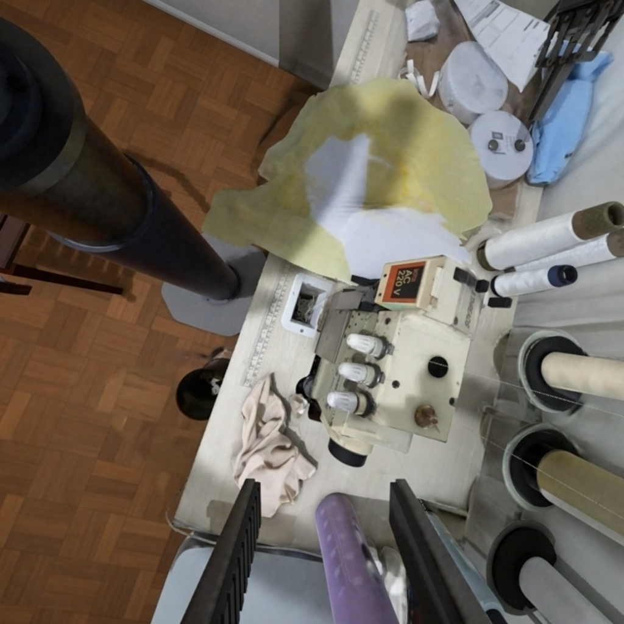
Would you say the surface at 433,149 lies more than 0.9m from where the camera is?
Nope
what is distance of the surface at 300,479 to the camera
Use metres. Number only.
0.379
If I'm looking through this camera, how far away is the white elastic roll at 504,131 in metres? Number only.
0.444
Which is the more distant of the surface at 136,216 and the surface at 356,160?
surface at 356,160
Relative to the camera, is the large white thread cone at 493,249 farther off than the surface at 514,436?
Yep
